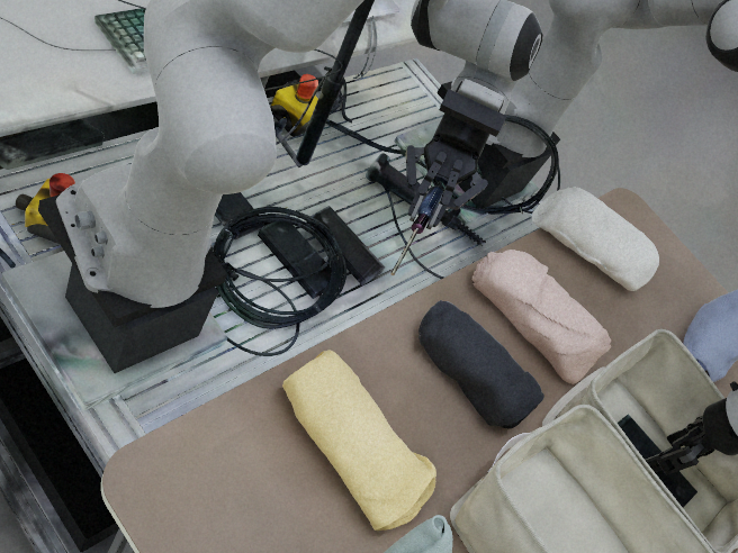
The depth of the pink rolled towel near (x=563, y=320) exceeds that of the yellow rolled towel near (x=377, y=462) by 0.26 m.
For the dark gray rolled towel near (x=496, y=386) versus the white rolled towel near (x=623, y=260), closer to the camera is the dark gray rolled towel.
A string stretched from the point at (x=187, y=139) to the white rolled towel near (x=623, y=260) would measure 0.90 m.
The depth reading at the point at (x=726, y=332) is 1.44 m.
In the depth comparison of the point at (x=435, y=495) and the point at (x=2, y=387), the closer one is the point at (x=435, y=495).
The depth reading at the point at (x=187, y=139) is 0.81 m.
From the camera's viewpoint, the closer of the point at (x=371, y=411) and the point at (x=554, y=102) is the point at (x=371, y=411).
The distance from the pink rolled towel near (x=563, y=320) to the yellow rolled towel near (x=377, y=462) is 0.42 m.
